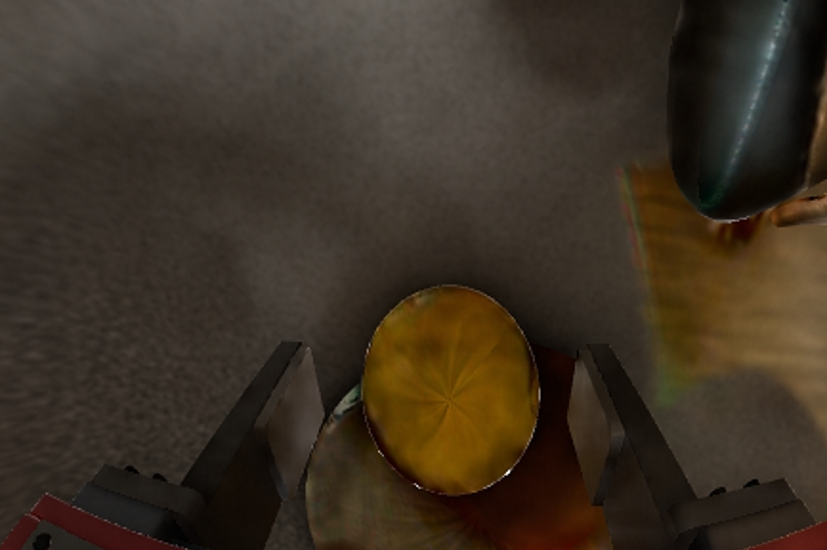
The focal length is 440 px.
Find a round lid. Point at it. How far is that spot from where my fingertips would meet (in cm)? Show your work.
Where the fingertips would meet: at (442, 387), depth ≈ 12.4 cm
Round lid: at (472, 405), depth ≈ 14.5 cm
Forward = object depth − fingertip depth = 14.5 − 12.4 = 2.1 cm
Right of the fingertips ≈ 0.9 cm
Down from the fingertips ≈ 1.2 cm
Distance = √(forward² + right² + down²) = √(2.1² + 0.9² + 1.2²) = 2.6 cm
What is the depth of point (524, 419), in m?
0.14
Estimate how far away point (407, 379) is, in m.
0.14
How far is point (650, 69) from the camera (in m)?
0.14
